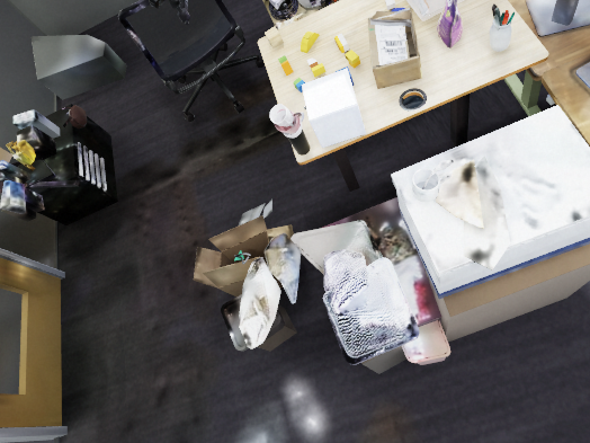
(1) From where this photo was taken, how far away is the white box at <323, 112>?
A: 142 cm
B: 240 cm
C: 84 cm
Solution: A
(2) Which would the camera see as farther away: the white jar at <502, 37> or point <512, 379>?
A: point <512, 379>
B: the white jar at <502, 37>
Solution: A
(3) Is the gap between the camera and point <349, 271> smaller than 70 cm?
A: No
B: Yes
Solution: A
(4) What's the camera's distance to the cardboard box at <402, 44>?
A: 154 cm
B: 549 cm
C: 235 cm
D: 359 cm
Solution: A
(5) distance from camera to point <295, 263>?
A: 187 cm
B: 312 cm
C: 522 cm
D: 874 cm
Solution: A
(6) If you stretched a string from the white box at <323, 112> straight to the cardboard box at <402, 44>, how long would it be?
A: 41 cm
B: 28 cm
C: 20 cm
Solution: A
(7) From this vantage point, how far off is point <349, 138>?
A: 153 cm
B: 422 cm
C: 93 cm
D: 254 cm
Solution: A
